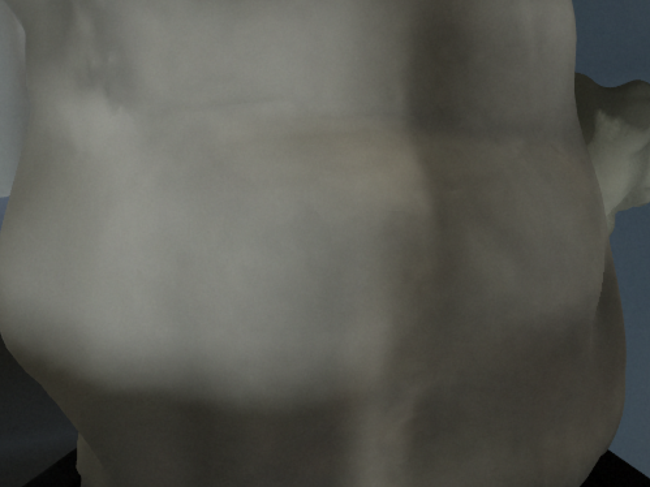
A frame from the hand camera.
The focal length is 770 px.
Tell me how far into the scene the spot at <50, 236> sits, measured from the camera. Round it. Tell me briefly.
7 cm, roughly.

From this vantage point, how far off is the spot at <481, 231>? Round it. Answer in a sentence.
It's about 7 cm away.

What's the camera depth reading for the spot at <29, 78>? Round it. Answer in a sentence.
The spot at <29, 78> sits about 7 cm away.

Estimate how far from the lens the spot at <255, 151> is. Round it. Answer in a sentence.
It's roughly 6 cm from the lens.

